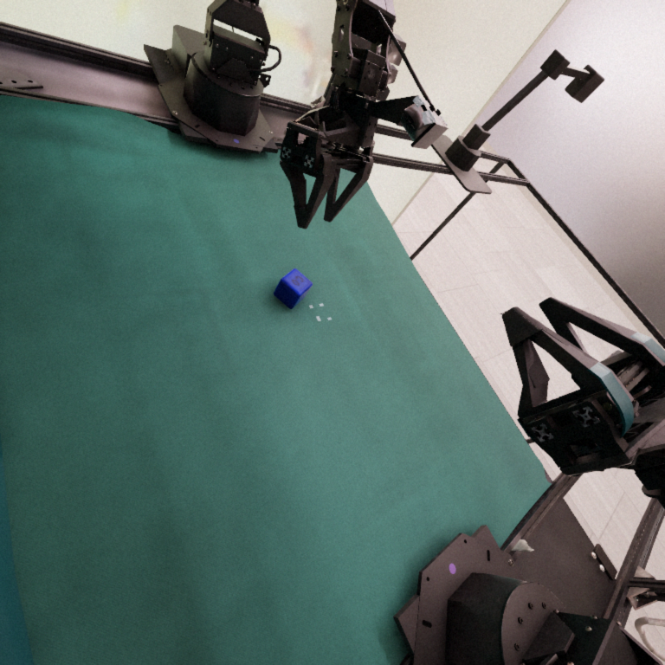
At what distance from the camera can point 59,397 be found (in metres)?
0.33

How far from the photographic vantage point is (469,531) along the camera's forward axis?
46.8cm

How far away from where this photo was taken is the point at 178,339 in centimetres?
41.6

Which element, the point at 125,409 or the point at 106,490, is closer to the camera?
the point at 106,490

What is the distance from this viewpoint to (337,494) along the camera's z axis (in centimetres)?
40.9

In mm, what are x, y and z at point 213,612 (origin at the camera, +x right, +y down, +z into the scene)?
(-109, 257, 303)

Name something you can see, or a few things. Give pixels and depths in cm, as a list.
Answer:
- blue block [286, 290]: 49.9 cm

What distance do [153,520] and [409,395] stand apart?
383 millimetres

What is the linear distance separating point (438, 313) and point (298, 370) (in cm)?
36.7

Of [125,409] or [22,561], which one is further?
[125,409]

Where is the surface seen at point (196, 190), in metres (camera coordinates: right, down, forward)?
(-0.230, -0.239, 0.558)

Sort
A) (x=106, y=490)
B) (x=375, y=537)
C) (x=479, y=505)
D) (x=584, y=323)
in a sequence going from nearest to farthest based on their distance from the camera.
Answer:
1. (x=584, y=323)
2. (x=106, y=490)
3. (x=375, y=537)
4. (x=479, y=505)

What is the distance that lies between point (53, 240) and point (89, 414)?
0.759 ft

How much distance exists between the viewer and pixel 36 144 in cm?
46.1

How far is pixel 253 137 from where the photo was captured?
2.189ft

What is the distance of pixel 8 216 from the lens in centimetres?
39.7

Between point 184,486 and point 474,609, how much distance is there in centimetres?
33.0

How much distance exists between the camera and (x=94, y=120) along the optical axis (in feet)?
1.69
